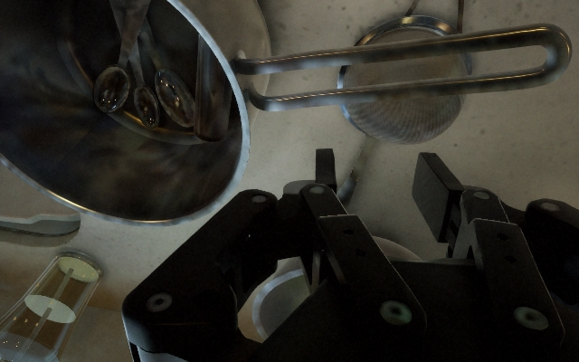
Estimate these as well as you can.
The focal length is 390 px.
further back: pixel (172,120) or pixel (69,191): pixel (172,120)
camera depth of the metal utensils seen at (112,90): 0.308 m
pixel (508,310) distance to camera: 0.074 m
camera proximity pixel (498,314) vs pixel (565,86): pixel (498,314)
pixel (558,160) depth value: 0.307 m
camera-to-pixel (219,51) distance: 0.175 m
